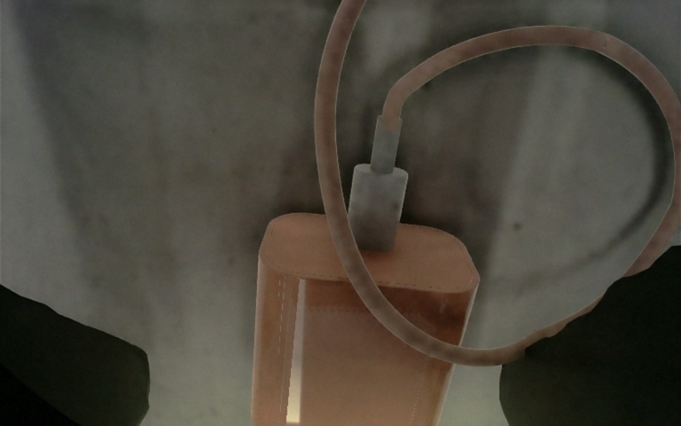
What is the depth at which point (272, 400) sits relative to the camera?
93 millimetres

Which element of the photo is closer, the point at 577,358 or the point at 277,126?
the point at 577,358

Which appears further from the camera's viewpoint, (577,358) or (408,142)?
(408,142)

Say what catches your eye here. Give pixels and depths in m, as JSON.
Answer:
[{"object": "pink cable", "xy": [331, 185], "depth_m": 0.068}]

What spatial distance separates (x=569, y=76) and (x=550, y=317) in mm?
59

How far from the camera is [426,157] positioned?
0.099m

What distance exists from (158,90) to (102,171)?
23 millimetres

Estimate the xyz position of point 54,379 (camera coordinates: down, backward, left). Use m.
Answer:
(0.026, -0.071, 0.044)

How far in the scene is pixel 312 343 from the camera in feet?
0.282

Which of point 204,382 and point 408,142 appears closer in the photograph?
point 408,142

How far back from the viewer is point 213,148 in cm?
9.9

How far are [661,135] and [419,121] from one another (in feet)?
0.168

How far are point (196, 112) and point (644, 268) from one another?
100 mm

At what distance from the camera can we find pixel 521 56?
9.0 centimetres

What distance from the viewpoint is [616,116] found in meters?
0.095

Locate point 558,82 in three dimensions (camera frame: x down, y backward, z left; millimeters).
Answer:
(-26, -92, -44)

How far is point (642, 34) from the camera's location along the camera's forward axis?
0.290ft

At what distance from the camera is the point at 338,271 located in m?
0.083
